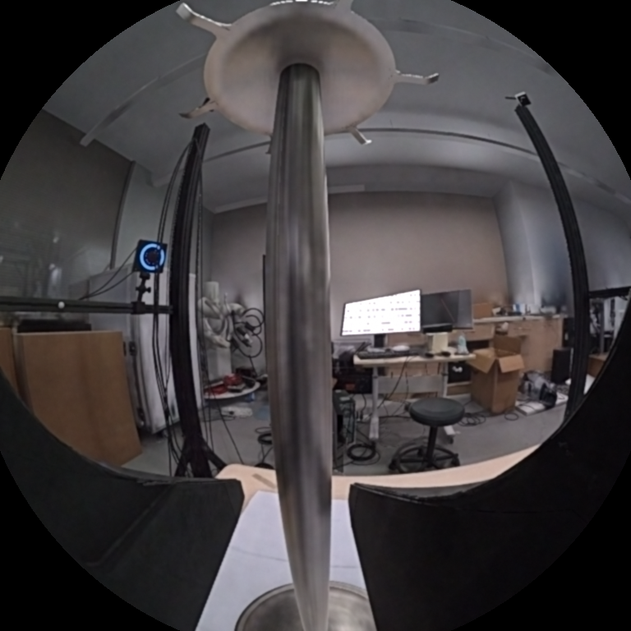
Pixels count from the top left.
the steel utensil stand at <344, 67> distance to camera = 0.064 metres
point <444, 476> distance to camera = 0.322 metres
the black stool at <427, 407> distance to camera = 1.044 metres
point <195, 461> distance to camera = 0.956 metres
